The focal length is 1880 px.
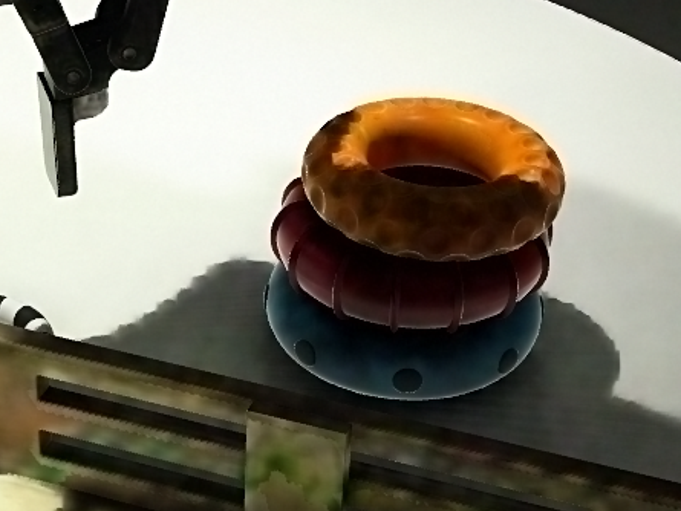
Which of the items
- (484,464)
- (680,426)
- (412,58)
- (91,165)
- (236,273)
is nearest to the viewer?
(484,464)

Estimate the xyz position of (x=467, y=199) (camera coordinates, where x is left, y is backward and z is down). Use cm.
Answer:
(-4.1, -60.5, -1.8)

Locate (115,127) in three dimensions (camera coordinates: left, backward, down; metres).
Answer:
(0.096, -0.808, -0.055)

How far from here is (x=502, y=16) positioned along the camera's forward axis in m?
0.93

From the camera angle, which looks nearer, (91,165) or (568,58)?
(91,165)

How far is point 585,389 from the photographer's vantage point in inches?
25.85

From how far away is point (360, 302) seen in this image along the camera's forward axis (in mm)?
620

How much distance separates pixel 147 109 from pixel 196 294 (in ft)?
0.50

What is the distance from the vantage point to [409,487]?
1.800ft

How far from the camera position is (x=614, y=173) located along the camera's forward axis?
2.606 feet

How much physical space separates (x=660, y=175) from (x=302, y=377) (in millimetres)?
218

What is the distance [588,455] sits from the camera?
0.62 m

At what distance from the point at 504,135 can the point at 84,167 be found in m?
0.21

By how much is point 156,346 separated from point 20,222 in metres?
0.10

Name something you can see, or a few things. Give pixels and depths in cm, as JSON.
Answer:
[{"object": "orange ring", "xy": [469, 228], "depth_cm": 60.3}]

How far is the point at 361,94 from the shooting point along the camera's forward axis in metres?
0.85

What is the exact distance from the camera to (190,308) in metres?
0.69

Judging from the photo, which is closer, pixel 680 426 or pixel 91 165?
pixel 680 426
